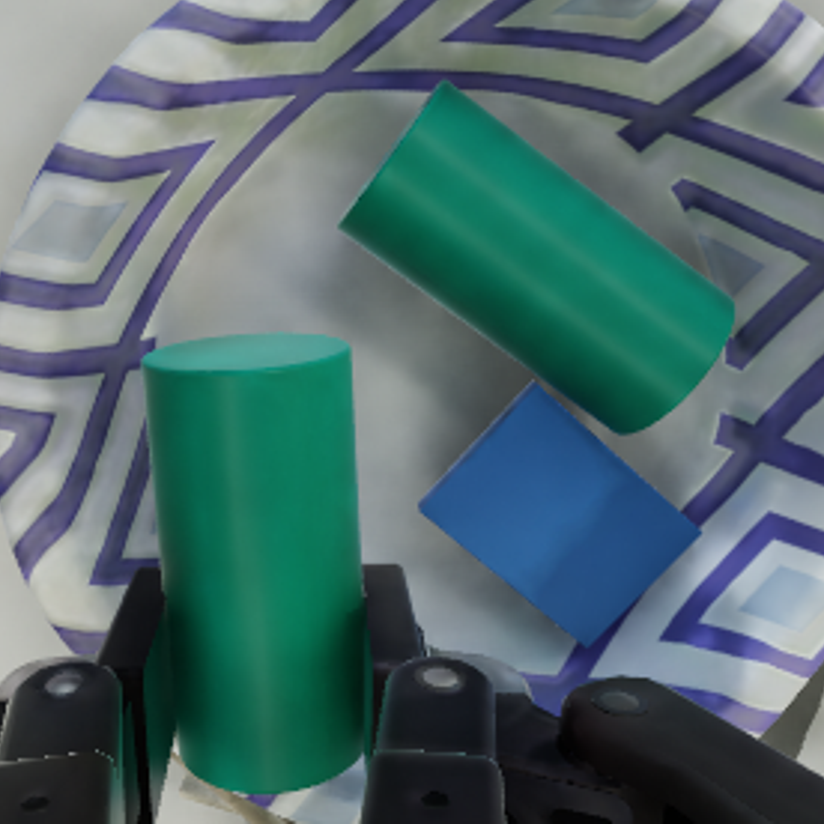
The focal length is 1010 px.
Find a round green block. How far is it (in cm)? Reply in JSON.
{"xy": [270, 625], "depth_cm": 13.4}
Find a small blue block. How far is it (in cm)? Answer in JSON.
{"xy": [577, 509], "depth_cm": 17.4}
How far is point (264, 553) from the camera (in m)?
0.132
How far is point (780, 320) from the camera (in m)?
0.170
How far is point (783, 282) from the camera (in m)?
0.167
